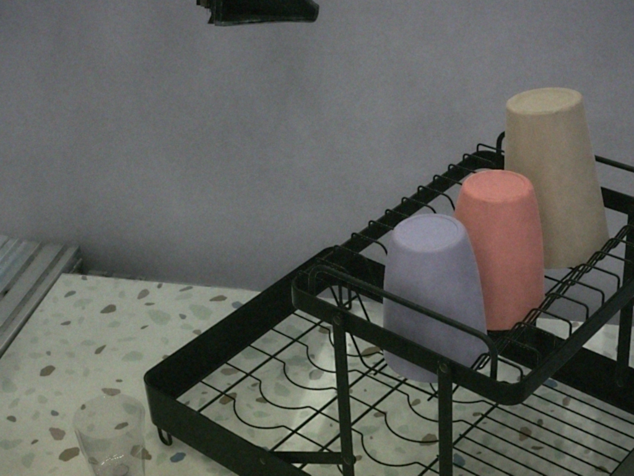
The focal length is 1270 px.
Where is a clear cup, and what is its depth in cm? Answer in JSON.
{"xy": [106, 448], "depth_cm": 109.1}
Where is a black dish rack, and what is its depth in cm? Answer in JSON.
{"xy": [554, 359], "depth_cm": 87.5}
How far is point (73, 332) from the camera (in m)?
1.349
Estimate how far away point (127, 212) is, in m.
1.453
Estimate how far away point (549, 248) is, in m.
1.012
